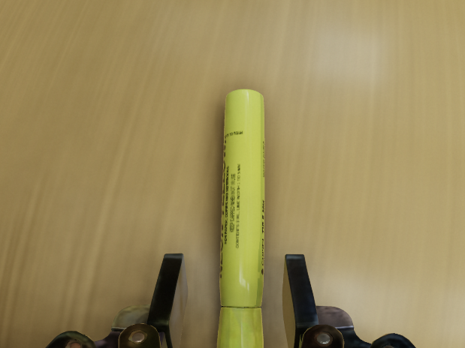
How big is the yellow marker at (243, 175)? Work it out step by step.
Actual span ≈ 9.1 cm
Edges: (240, 307), (245, 89)
Span in pixels = sqrt((245 - 240)^2 + (307 - 89)^2) = 218 px
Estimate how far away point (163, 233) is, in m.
0.170
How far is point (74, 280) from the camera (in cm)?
16.5
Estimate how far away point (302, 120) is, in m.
0.183
